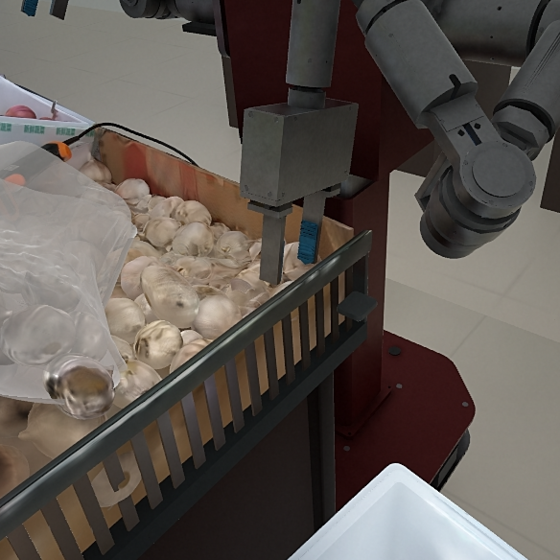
camera-to-surface at <244, 157> distance	56.5 cm.
the surface at <439, 5> vs the surface at <535, 154> nearer camera	The surface at <535, 154>.
lens-to-surface at <46, 439> distance	51.1 cm.
Distance (the surface at <439, 5>, the surface at <90, 402>)	60.0 cm.
